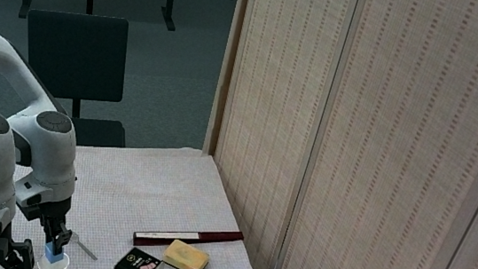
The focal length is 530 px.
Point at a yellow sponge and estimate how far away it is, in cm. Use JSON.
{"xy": [194, 265], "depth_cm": 140.5}
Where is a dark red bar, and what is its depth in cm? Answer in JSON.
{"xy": [149, 235], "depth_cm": 148.6}
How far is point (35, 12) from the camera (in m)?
2.31
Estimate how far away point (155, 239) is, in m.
1.48
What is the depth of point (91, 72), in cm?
247.8
